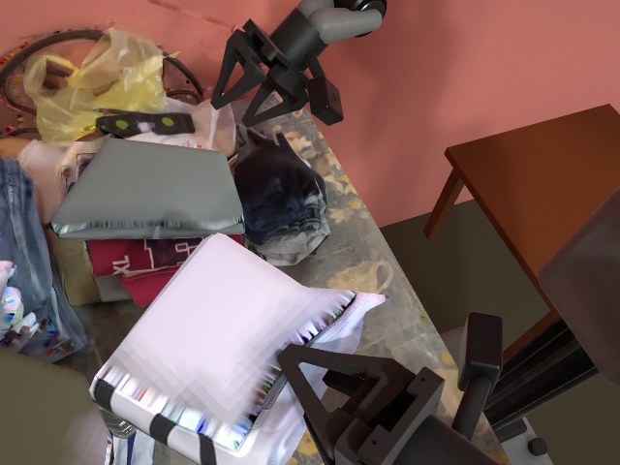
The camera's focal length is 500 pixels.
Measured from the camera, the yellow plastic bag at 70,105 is 80.1 cm away.
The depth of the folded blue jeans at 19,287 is 54.9 cm.
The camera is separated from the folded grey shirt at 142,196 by 68.7 cm.
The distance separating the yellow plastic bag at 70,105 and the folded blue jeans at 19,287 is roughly 36.9 cm.
